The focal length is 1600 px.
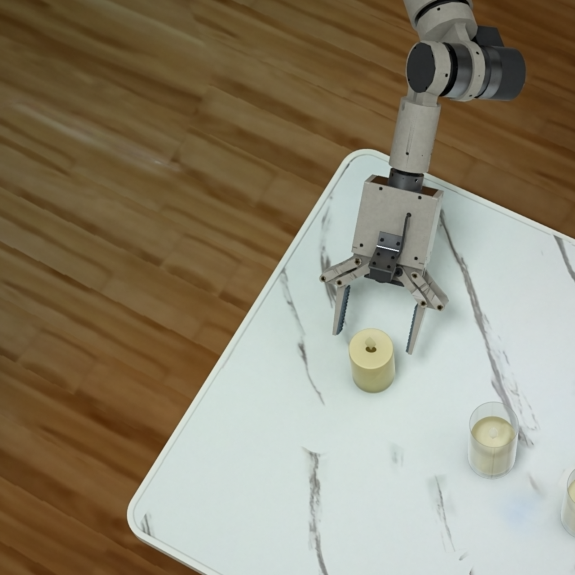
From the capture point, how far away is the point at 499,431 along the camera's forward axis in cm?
170.6

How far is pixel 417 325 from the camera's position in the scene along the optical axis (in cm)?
174.3

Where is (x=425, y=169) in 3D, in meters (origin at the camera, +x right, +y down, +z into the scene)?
(0.147, -0.125, 1.697)

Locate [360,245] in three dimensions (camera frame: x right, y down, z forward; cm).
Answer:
(7.9, -4.6, 172.6)

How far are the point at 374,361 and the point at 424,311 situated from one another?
3.02 inches

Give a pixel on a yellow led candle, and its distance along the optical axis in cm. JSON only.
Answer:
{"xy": [366, 375], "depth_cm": 175.5}

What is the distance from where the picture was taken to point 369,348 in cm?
175.1

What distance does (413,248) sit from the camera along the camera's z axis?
1711mm

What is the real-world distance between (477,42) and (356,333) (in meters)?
0.344

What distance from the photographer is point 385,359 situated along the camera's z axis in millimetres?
1741

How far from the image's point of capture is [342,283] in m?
1.748

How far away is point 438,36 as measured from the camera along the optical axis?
171.2 cm

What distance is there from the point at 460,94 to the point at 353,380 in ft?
1.141

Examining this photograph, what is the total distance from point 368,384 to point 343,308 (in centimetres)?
9.0

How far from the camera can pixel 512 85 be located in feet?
5.582

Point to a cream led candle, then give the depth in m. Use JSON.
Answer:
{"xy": [492, 460], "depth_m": 1.692}
